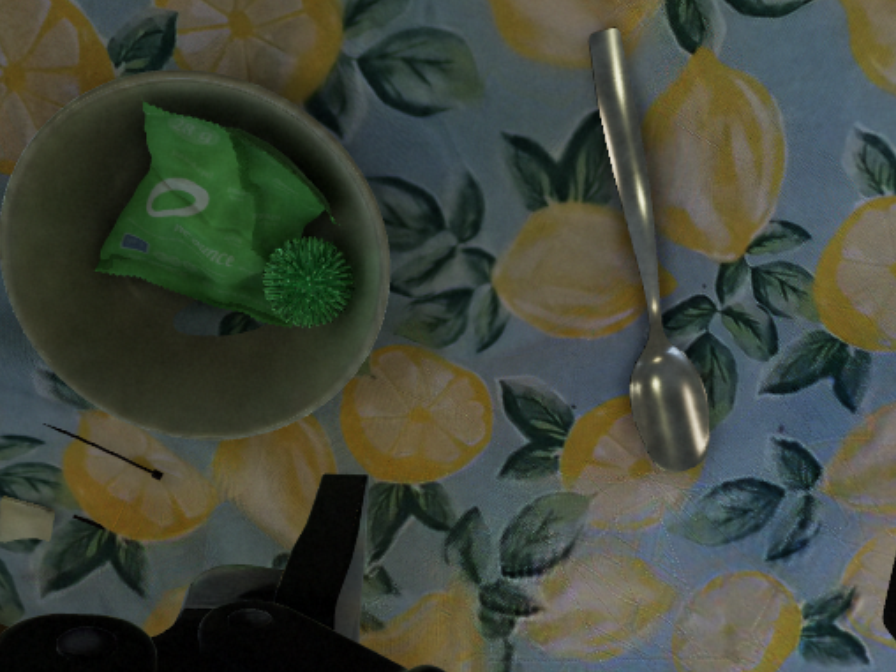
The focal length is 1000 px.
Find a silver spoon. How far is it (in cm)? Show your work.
Location: (662, 374)
Opposite edges: (595, 32), (682, 470)
Size in pixels = sqrt((682 - 595)^2 + (470 - 32)^2) = 447 px
Physical size: about 20.8 cm
Depth = focal length * physical size / size in pixels = 1000 * 20.8 / 447 = 46.5 cm
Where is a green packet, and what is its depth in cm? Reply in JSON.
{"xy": [214, 214], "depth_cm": 40.0}
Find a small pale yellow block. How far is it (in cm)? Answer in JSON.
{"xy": [34, 517], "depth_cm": 48.5}
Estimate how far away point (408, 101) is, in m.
0.427
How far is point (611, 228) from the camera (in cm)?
45.7
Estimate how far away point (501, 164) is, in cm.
44.1
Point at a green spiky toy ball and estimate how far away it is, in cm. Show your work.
Location: (286, 279)
Opposite edges: (298, 238), (319, 322)
Size in pixels = sqrt((319 - 298)^2 + (322 - 238)^2) = 87 px
Physical size: about 3.6 cm
Depth = focal length * physical size / size in pixels = 1000 * 3.6 / 87 = 41.4 cm
